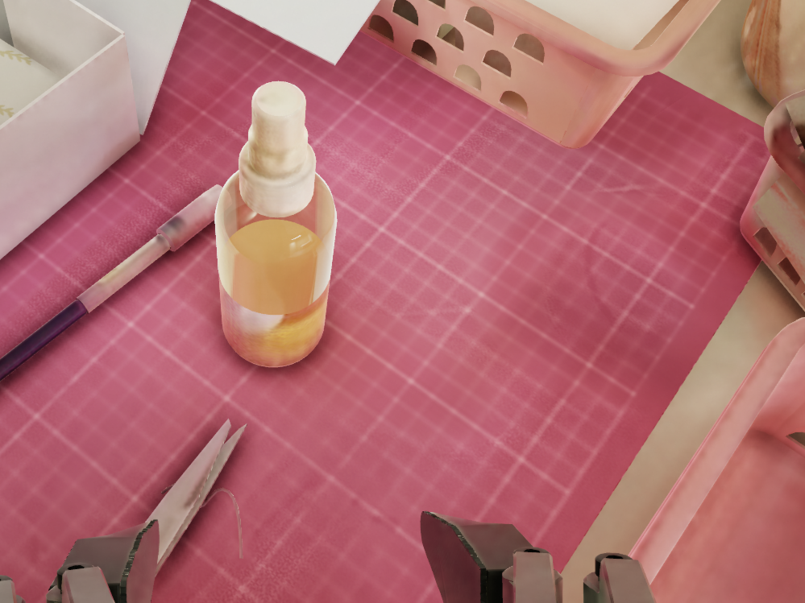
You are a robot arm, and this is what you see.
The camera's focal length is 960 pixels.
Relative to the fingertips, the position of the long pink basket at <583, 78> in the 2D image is higher.
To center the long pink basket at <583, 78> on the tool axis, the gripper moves 12.6cm right and 13.4cm up.
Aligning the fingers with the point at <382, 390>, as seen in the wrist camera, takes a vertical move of 1.0cm up.
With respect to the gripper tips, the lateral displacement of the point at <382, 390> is 4.2cm right.
